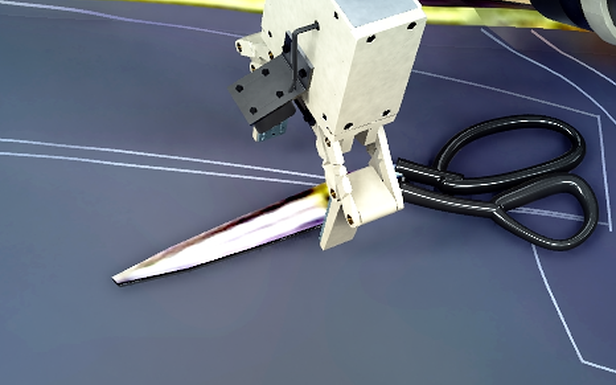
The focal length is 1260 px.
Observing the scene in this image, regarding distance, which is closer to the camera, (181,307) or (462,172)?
(181,307)

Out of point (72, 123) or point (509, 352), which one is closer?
point (509, 352)

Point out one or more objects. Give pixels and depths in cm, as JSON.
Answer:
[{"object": "black handled scissors", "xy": [525, 188], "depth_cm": 80.4}]

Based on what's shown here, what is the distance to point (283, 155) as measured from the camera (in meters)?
0.81

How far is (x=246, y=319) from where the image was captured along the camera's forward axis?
73.9cm

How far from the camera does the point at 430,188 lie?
2.664ft

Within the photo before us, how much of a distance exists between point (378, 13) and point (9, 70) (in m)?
0.32

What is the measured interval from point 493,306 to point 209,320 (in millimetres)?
173

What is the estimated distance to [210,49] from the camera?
85.6 cm

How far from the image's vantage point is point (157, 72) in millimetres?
839

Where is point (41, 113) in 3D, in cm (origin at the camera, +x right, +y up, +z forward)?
(-17.0, 5.1, 80.7)

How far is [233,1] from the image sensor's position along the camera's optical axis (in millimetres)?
868

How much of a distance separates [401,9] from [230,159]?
23.4cm

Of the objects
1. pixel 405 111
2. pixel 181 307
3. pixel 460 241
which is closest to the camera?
pixel 181 307

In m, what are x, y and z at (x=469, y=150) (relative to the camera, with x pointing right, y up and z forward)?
(0.107, 0.028, 0.834)

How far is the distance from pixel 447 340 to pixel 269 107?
193 mm

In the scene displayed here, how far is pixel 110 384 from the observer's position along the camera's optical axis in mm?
704

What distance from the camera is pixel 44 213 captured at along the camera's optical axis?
76.3 cm
